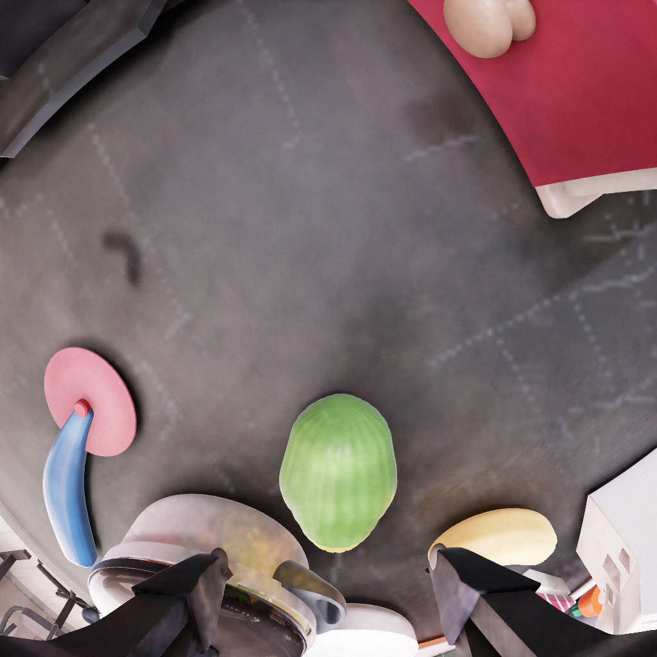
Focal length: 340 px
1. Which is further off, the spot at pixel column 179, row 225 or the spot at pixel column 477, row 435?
The spot at pixel column 477, row 435
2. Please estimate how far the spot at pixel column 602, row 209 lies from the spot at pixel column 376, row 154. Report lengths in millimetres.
118 mm
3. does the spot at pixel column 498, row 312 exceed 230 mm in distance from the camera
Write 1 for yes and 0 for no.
0
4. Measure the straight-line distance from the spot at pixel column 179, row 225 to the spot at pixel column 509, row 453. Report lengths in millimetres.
194 mm
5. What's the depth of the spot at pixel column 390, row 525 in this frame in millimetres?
167 mm
